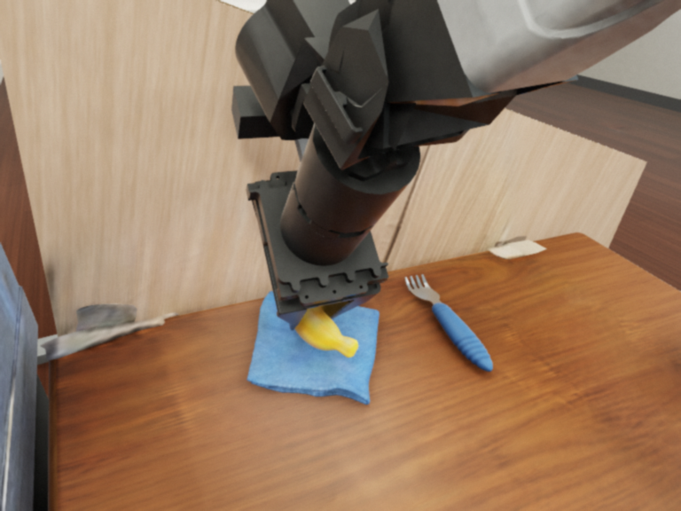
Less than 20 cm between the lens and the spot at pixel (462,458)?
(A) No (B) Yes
(A) No
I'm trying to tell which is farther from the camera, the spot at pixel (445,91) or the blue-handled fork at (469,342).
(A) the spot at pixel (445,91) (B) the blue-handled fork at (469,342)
(B) the blue-handled fork at (469,342)
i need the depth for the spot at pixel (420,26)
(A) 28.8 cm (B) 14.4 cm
(B) 14.4 cm
